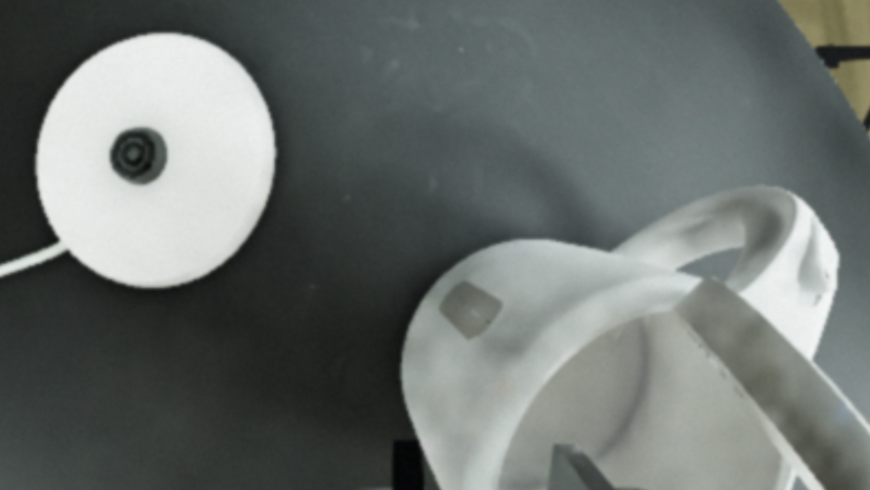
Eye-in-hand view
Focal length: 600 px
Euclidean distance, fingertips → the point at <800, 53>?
Straight-line range from the fingertips to the point at <800, 53>: 345 millimeters.
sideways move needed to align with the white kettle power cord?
Measured left/right from the fingertips, the white kettle power cord sits 212 millimeters left.
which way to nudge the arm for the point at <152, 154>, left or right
Relative to the gripper, the point at <152, 154> is on the left.
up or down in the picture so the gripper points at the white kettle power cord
To point right at the white kettle power cord, the image-frame shift for the gripper is up.
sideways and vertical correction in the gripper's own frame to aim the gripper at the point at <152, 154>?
The in-plane displacement from the gripper axis to the point at <152, 154> amounts to 143 millimeters left and 103 millimeters up.
